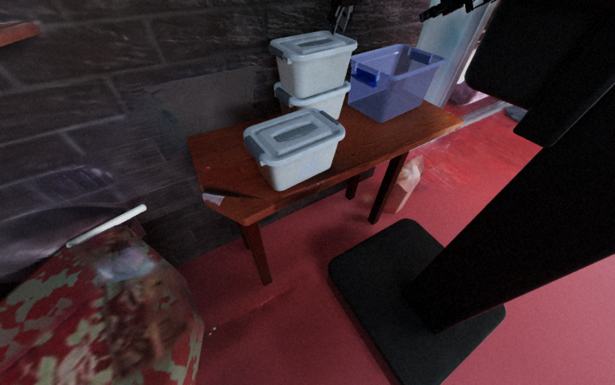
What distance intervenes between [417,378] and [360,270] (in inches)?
15.83

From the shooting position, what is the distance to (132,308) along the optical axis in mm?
575

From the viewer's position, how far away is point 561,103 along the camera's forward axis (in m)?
0.341

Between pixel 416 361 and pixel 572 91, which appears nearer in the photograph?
pixel 572 91

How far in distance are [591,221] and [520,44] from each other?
314 millimetres

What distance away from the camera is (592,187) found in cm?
36.0

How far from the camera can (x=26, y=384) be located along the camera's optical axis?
47.6cm

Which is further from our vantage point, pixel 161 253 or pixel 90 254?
pixel 161 253

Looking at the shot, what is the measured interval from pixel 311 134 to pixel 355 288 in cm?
71.4

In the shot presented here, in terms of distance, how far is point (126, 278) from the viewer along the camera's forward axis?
623 mm

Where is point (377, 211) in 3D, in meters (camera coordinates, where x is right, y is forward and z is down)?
(0.417, 1.343, 0.112)

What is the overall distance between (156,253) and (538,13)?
98.1cm

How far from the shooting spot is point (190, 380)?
54.2cm

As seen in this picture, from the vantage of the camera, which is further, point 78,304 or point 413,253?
point 413,253

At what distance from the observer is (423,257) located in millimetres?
1079

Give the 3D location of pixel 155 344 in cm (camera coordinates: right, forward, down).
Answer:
(-35.3, 52.6, 35.3)

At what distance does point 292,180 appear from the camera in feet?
2.031
